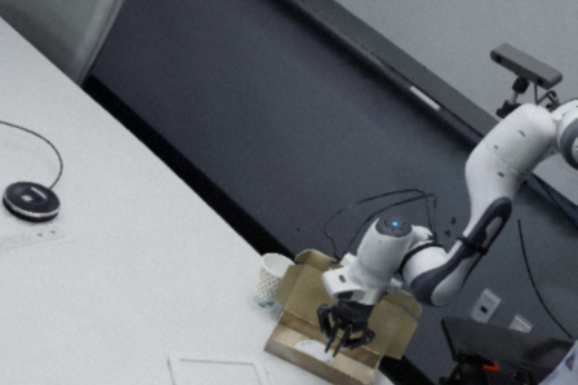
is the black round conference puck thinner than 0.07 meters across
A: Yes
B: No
B
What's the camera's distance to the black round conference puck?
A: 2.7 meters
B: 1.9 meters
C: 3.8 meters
A
